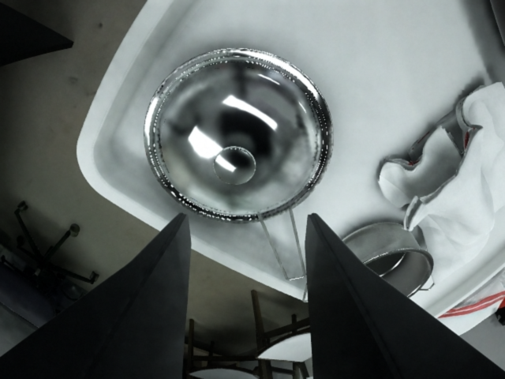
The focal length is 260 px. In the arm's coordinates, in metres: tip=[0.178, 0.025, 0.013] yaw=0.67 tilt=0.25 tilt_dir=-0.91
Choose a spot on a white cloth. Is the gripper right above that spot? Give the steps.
White cloth: pixel (454, 182)
Spot straight below the gripper: (249, 167)
Offset right in the image ~ 0.115 m
Offset up in the image ~ -0.006 m
Image right, in the arm's axes = (cos(yaw), sin(yaw)) = (cos(0.67), sin(0.67)) = (0.784, 0.621)
Image up, in the arm's axes = (-sin(yaw), cos(yaw)) = (-0.621, 0.784)
Move = offset right * image right + offset up * image up = 0.115 * (0.784, 0.621) + (-0.006) * (-0.621, 0.784) = (0.094, 0.067) m
Target = tip + move = (0.178, 0.025) + (0.094, 0.067) = (0.272, 0.092) m
Distance to move = sqrt(0.094**2 + 0.067**2) = 0.115 m
Lined up (within 0.02 m)? 0.115 >= 0.02, so no
